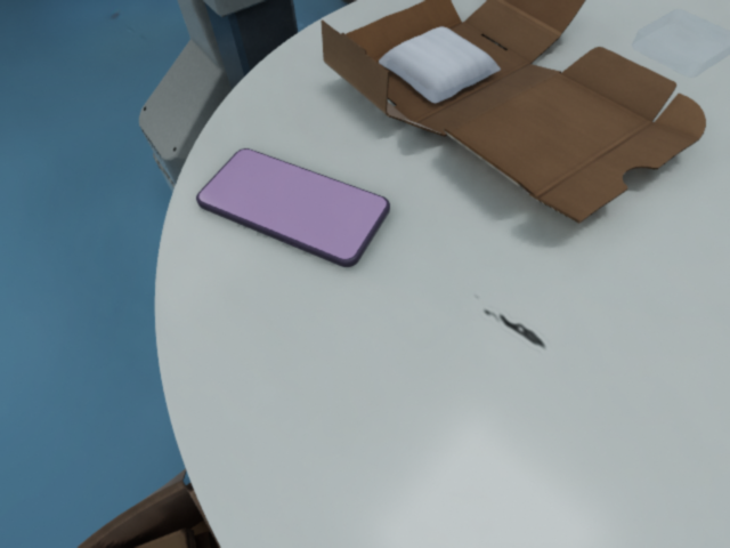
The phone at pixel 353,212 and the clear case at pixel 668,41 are 0.369 m apart.
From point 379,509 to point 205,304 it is 0.179 m.
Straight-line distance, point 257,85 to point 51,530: 1.041 m.
